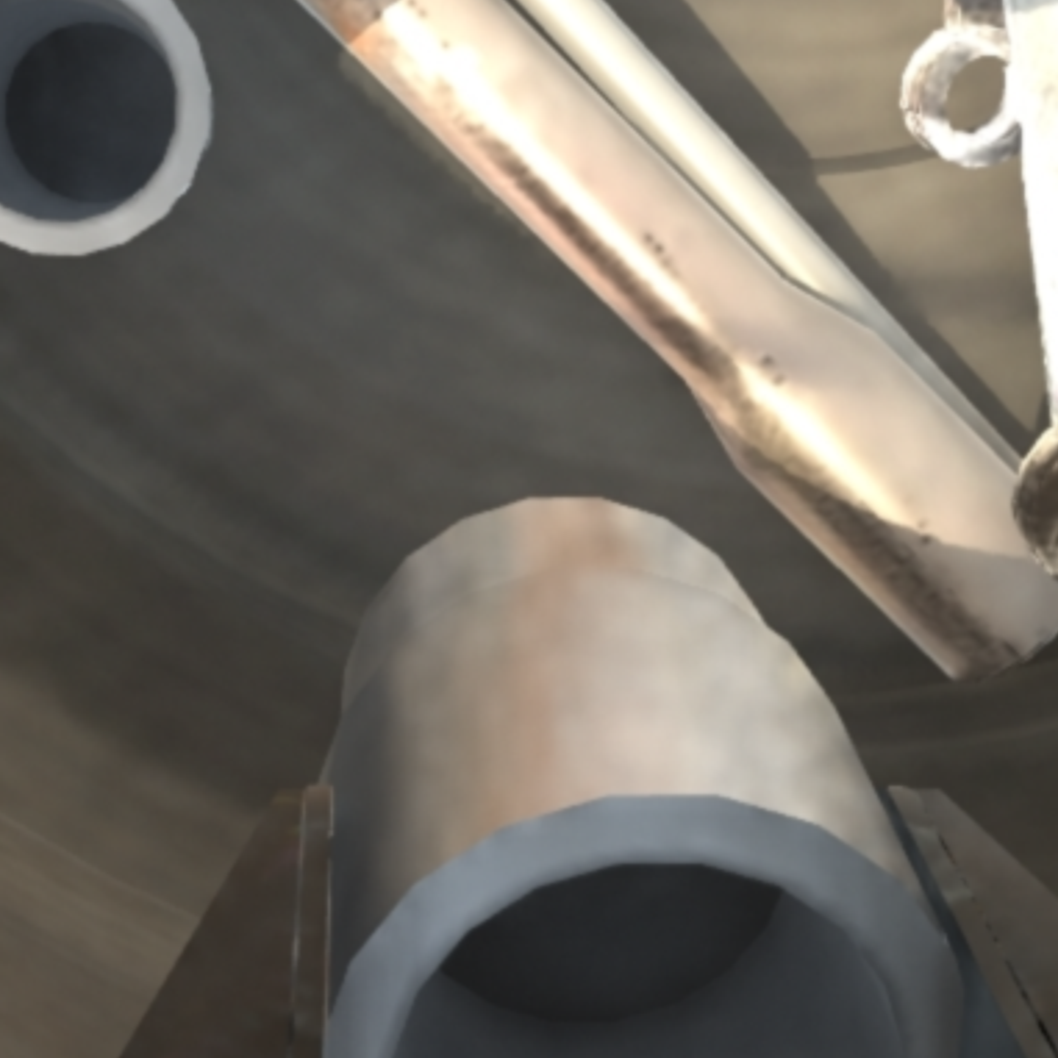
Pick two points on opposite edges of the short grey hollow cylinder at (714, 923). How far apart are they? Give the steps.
Physical span ≈ 2.4 cm
Opposite edges: (330, 935), (935, 917)
Apparent span = √((935 - 330)² + (935 - 917)²) = 605 px
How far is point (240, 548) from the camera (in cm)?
30.2
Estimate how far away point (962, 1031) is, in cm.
9.9
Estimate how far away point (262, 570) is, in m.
0.302
